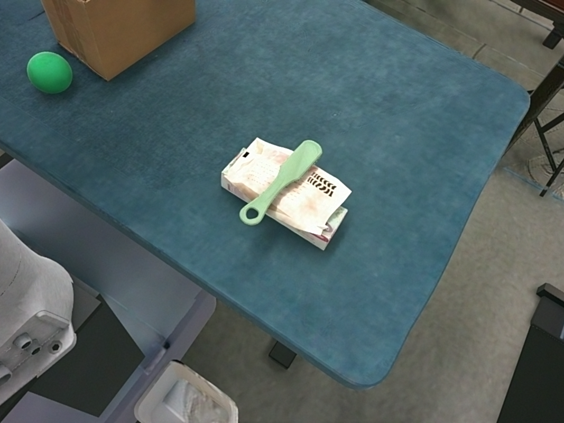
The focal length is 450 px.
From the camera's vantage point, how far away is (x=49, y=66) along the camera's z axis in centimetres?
71.9

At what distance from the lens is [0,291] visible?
0.454 metres

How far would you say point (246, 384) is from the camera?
4.241 feet

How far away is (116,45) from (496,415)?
4.558 ft

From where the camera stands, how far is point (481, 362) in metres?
1.397

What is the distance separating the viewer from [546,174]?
5.921 ft

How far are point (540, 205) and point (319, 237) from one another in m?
1.424

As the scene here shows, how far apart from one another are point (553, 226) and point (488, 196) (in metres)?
0.262

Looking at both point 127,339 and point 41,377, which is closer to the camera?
point 41,377

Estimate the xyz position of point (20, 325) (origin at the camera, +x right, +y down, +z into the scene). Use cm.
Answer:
(-28.3, 12.4, 49.9)

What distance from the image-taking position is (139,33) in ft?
2.570

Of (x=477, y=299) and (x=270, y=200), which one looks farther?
(x=477, y=299)

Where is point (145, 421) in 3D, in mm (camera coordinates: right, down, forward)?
(-303, 465, 1011)

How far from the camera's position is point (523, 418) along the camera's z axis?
4.324 ft

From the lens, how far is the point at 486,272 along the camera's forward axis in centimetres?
155.6

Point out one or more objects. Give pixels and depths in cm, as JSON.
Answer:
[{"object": "green ball", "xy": [48, 72], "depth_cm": 71.9}, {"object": "green comb", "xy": [310, 155], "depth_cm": 66.0}]

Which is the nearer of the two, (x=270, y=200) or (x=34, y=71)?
(x=270, y=200)

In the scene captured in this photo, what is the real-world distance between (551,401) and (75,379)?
1346 mm
